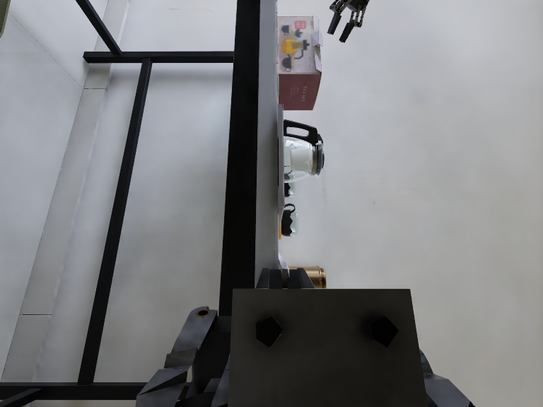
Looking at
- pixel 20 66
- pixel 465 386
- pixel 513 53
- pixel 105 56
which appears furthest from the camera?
pixel 513 53

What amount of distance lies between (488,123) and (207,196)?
1.065 m

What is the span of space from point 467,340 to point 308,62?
89.7 centimetres

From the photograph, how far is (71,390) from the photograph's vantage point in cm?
63.1

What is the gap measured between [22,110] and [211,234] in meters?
0.651

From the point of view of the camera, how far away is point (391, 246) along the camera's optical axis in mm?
798

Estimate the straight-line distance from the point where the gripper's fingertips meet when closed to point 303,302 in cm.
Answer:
13.1

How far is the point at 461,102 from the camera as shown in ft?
3.190

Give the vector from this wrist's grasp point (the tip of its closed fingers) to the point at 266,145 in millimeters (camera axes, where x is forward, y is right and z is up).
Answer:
(61, -12, 105)

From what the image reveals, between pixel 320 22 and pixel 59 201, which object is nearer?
pixel 59 201

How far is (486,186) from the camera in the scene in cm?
86.4

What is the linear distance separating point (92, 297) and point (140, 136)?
0.554 meters

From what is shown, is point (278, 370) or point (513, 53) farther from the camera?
point (513, 53)

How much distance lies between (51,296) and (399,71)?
143.5cm

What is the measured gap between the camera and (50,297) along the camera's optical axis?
2.422 ft

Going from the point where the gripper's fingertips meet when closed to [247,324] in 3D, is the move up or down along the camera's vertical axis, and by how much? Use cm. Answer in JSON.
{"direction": "up", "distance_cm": 3.6}

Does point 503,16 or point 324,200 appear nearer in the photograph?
point 324,200

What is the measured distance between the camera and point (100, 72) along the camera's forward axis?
99.5 centimetres

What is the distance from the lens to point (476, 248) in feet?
2.620

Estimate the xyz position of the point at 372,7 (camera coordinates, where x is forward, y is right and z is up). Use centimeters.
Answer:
(112.9, 45.3, 87.7)

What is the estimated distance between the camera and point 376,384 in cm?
3.5

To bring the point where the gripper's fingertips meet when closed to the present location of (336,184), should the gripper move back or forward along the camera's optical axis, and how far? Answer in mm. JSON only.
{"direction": "forward", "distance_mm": 700}

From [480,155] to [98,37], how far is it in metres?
1.561

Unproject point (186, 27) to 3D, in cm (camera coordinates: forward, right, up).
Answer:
(108.2, -36.5, 75.3)

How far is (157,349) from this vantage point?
70.4 cm

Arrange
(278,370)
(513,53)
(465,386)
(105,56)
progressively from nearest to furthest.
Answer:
(278,370) < (465,386) < (105,56) < (513,53)

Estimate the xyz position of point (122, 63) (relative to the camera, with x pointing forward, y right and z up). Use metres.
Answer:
(1.023, -0.603, 0.568)
